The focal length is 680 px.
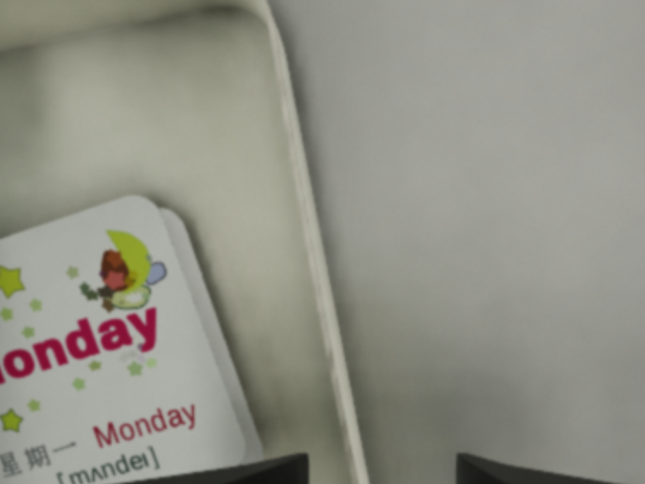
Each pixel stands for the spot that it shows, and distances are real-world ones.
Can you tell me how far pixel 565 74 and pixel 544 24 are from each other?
1.8 cm

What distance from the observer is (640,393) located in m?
0.229

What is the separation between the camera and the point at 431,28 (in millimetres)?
224

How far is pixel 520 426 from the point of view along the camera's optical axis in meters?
0.239

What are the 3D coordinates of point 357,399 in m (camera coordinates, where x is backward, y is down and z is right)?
(-0.249, 0.057, 0.014)

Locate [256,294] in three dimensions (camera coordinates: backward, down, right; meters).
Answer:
(-0.246, 0.018, -0.022)

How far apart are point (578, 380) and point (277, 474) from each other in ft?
0.470

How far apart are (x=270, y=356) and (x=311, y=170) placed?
0.068 metres

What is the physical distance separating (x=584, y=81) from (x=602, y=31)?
1.7 centimetres

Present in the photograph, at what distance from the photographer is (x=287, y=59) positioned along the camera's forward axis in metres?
0.235

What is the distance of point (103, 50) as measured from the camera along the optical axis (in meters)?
0.244

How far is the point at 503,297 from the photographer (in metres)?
0.233

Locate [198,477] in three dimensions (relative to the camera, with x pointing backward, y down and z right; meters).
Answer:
(-0.108, 0.036, -0.018)

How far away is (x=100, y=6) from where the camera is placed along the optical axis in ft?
0.739

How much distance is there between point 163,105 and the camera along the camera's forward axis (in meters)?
0.242

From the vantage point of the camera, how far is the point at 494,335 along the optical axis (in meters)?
0.236

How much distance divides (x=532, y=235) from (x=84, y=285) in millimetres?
152

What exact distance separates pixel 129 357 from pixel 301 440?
0.066 m
